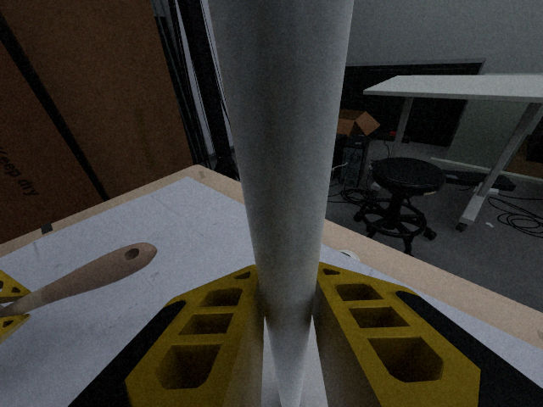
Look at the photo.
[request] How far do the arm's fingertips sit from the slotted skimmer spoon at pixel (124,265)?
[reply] roughly 13.5 centimeters
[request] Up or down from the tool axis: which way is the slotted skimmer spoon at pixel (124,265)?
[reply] down
